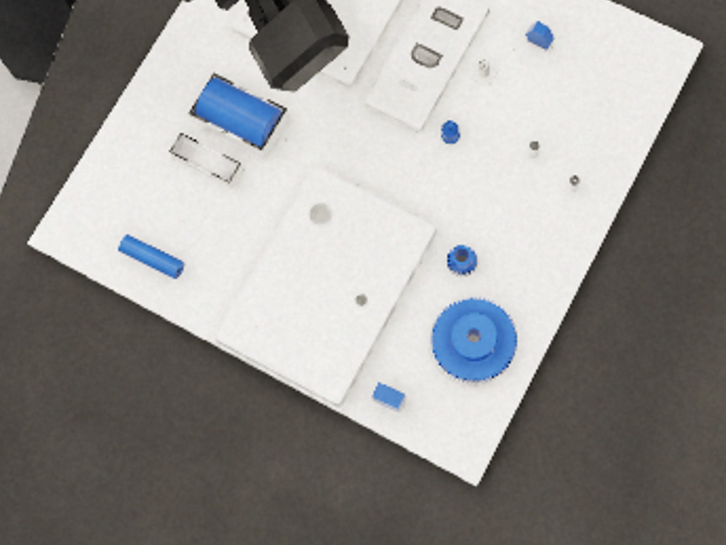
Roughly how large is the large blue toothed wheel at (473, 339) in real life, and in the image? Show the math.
Actual span ≈ 6.3 cm
Opposite edges: (430, 347), (516, 333)
Apparent span = √((516 - 430)² + (347 - 333)²) = 87 px
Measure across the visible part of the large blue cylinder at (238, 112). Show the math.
Actual span ≈ 6.0 cm
Opposite edges: (200, 93), (271, 129)
Apparent span = √((271 - 200)² + (129 - 93)²) = 80 px
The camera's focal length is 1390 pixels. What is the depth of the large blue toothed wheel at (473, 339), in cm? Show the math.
Distance = focal length × actual span / apparent span = 1390 × 6.3 / 87 = 100.7 cm
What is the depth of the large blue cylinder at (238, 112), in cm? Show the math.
Distance = focal length × actual span / apparent span = 1390 × 6.0 / 80 = 104.2 cm
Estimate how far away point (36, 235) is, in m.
1.06
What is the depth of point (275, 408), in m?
1.02
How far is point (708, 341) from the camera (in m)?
1.02
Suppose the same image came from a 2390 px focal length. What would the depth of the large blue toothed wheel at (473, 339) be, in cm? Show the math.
Distance = focal length × actual span / apparent span = 2390 × 6.3 / 87 = 173.1 cm
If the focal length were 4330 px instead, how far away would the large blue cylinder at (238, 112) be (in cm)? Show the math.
Distance = focal length × actual span / apparent span = 4330 × 6.0 / 80 = 324.8 cm
